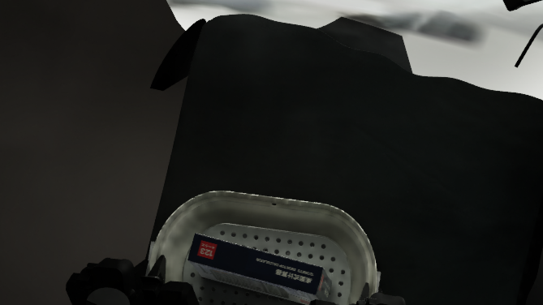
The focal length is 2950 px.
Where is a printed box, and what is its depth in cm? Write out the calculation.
Location: (296, 285)
Endpoints: (190, 252), (330, 290)
Apparent size = √((330 - 190)² + (290 - 252)²) = 145 px
True size ≈ 20.2 cm
Depth = focal length · true size / apparent size = 2950 · 20.2 / 145 = 411.0 cm
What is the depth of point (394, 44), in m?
4.18
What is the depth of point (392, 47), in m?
4.17
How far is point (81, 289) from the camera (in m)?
3.96
